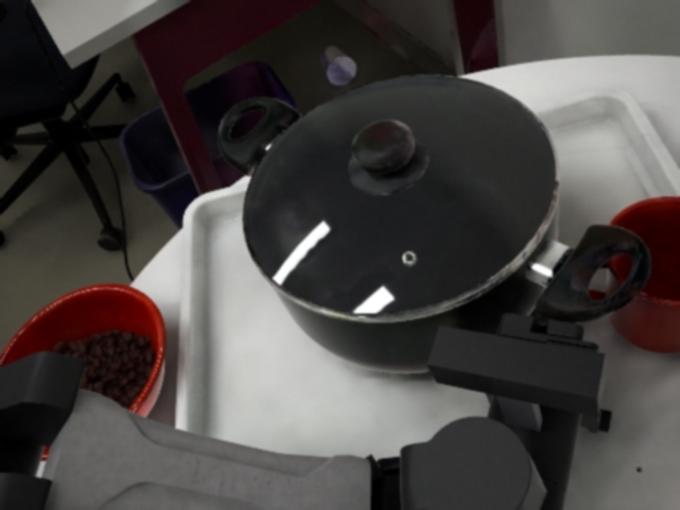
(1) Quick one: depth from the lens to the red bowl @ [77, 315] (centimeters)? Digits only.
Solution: 62.8
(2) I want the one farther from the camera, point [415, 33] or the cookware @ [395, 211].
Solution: point [415, 33]
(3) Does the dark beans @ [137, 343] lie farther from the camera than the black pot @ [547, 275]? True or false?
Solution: True
